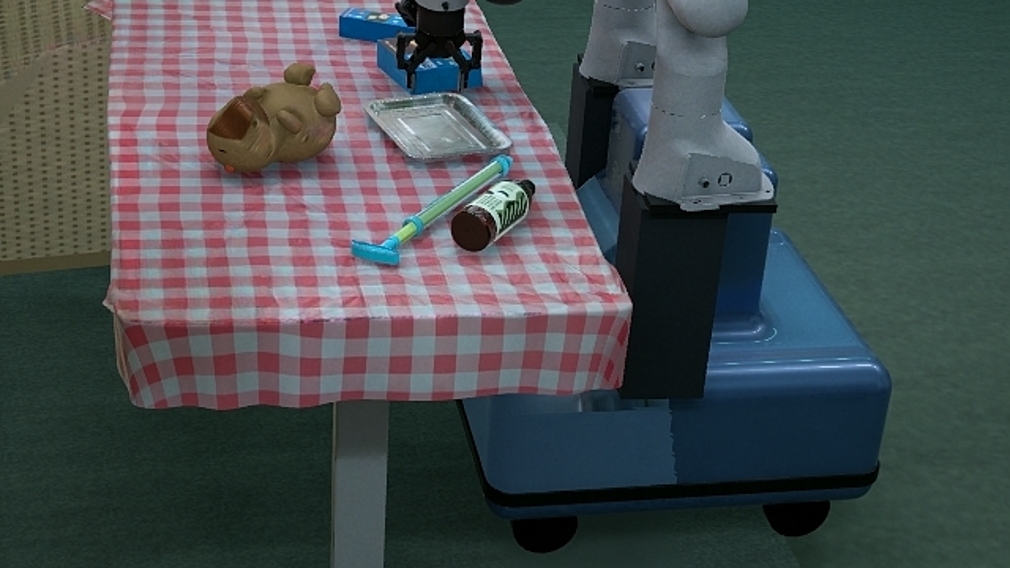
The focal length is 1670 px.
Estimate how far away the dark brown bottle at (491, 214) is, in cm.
248.6
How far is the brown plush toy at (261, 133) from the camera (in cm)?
259.0
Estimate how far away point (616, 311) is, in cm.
230.2
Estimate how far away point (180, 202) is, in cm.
251.3
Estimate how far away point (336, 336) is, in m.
2.240
